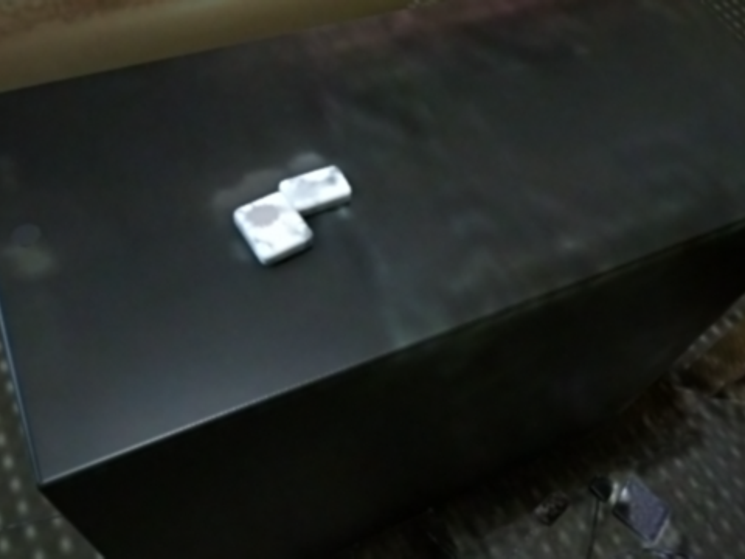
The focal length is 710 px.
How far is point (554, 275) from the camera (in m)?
0.393
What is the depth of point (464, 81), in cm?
47.0
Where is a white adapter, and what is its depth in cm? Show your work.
Location: (277, 232)
Edges: (248, 243), (347, 181)
Span in pixels = sqrt((347 - 248)^2 + (243 - 181)^2) = 117 px
True span: about 6.6 cm
Depth = focal length * true span / span in pixels = 710 * 6.6 / 117 = 40.1 cm
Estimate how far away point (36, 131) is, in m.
0.403
